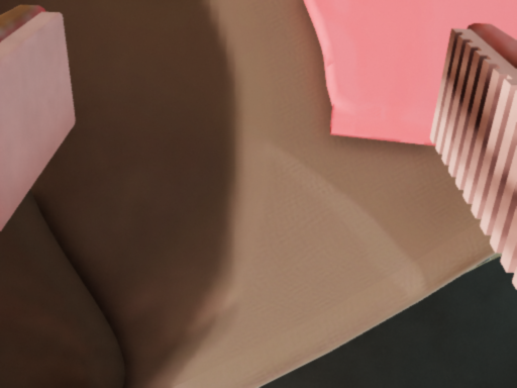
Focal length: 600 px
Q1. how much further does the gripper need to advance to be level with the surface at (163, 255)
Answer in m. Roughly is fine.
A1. approx. 0.11m

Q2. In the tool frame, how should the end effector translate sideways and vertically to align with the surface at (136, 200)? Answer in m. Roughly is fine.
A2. left: 0.05m and down: 0.10m

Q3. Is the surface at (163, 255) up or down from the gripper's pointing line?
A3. down

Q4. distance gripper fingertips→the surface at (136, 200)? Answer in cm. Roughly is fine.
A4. approx. 17cm

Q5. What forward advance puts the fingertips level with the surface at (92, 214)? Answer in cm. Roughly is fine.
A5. approx. 12cm

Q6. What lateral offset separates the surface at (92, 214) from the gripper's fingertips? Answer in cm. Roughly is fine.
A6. left: 7cm

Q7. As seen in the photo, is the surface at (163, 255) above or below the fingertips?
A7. below

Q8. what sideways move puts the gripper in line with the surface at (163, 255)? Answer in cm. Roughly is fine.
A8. left: 4cm

